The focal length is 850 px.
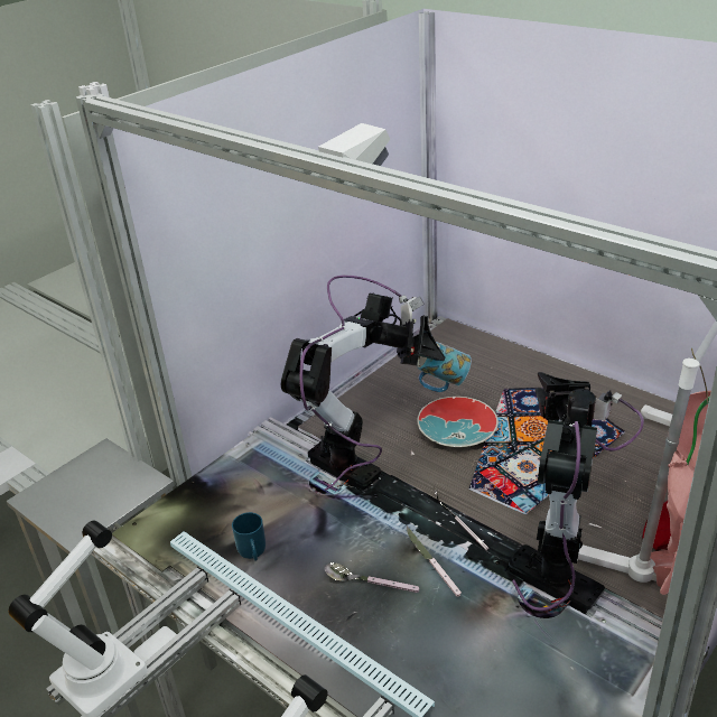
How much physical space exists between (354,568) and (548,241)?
1060 millimetres

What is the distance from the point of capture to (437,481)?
83.40 inches

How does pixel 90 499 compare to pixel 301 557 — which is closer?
pixel 301 557

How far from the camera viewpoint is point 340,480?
215.7 cm

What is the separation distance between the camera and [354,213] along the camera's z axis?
2367mm

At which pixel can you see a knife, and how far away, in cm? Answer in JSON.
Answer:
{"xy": [419, 545], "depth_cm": 193.2}

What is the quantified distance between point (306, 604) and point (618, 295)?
119.5cm

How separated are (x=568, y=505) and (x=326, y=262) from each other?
1034 millimetres

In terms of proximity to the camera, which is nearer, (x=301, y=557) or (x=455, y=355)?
(x=301, y=557)

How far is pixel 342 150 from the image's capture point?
1.288 m

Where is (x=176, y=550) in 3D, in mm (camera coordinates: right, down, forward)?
(-424, 448, 1974)

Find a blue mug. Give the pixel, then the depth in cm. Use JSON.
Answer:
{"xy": [459, 362], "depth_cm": 214.8}

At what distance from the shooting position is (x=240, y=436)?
7.564 feet

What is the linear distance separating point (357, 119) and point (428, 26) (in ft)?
1.077

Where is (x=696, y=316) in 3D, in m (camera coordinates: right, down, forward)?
(0.877, -0.109, 2.198)

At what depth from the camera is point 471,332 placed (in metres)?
2.676

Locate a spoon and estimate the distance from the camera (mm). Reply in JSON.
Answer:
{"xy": [345, 574], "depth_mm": 1878}

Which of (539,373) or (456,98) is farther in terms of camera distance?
(456,98)

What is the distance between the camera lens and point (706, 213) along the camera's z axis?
6.728 feet

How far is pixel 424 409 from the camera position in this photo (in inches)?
91.54
